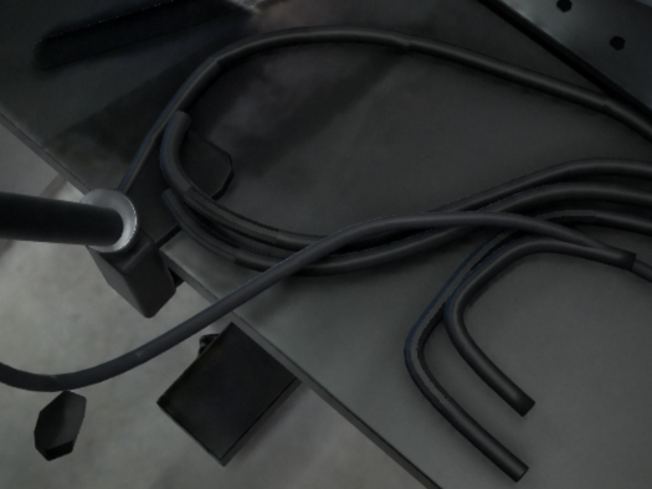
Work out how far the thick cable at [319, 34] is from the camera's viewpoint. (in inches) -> About 25.7in
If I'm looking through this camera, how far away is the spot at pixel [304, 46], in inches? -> About 26.0in
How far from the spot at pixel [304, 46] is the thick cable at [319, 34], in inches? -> About 0.4in
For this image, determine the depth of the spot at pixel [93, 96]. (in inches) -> About 26.0in
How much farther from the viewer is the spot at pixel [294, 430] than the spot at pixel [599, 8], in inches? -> About 28.4in
